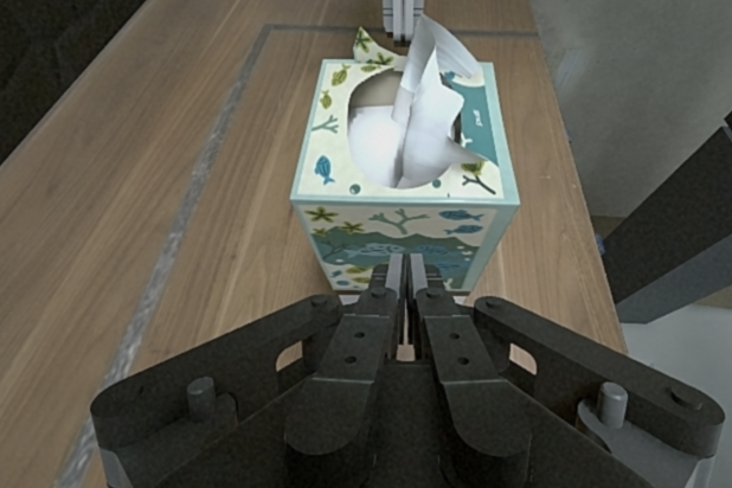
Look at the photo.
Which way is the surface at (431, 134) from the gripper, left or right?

right

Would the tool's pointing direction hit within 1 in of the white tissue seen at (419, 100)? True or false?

False.

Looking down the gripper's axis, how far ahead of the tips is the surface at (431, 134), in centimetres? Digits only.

2

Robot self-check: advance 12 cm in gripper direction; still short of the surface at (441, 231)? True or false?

False.

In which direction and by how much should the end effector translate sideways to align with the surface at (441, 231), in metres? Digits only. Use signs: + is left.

-0.02

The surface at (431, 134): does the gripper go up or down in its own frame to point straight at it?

up

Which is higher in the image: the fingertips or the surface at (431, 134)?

The surface at (431, 134).

